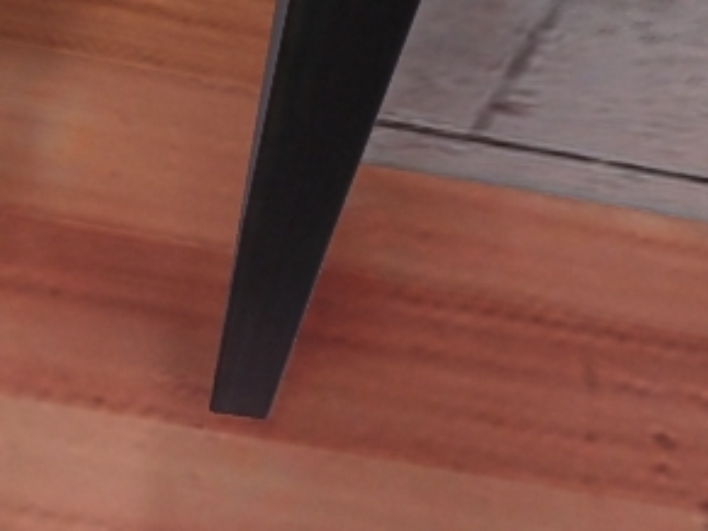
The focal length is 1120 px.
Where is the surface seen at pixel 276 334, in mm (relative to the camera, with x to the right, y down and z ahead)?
(-9, 8, 136)

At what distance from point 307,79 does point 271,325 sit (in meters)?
0.05

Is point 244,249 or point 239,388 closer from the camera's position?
point 244,249

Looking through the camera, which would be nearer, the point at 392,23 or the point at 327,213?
the point at 392,23

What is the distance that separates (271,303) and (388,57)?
50mm

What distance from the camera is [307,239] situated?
0.11 m

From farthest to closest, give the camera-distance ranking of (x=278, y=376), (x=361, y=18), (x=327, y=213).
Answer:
(x=278, y=376)
(x=327, y=213)
(x=361, y=18)

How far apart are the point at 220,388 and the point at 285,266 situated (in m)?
0.04

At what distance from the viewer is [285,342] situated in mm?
138

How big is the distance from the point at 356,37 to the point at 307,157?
0.058 feet

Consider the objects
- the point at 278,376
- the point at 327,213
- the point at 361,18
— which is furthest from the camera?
the point at 278,376

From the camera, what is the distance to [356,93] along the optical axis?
8.7 cm

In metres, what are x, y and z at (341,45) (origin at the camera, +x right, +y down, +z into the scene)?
(-0.001, -0.016, 0.081)

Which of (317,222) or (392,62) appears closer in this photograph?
(392,62)

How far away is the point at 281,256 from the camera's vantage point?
115 millimetres

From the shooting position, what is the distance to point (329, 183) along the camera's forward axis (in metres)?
0.10

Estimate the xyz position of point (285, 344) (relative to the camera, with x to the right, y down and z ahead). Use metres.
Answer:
(-0.008, 0.010, 0.139)

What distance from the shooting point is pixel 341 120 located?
0.09m

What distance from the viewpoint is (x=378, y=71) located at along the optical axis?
0.276 ft

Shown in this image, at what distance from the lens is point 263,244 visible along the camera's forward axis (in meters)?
0.11

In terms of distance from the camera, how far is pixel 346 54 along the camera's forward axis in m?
0.08
